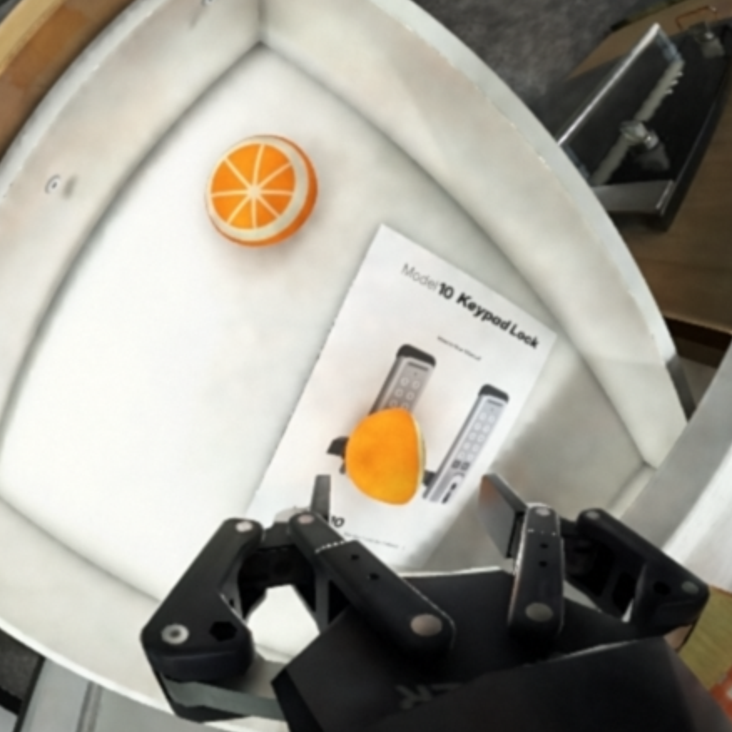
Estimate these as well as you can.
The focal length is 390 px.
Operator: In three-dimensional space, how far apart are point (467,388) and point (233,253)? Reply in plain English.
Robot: Point (467,388) and point (233,253) are 16.8 cm apart.
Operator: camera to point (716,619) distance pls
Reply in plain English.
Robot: Along the camera's viewing axis, point (716,619) is 9.2 cm out.
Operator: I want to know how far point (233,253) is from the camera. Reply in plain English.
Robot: The distance between the lens and point (233,253) is 20.3 cm.
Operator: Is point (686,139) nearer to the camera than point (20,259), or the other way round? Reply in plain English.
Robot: Checking point (20,259) against point (686,139), the one with less depth is point (20,259).
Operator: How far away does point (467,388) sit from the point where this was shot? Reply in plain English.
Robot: Relative to the camera, point (467,388) sits at a depth of 25.3 cm.
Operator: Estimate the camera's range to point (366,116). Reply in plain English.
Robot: The distance from the camera to point (366,116) is 19.7 cm.
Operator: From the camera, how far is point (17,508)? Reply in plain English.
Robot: Relative to the camera, point (17,508) sits at a depth of 19.9 cm.
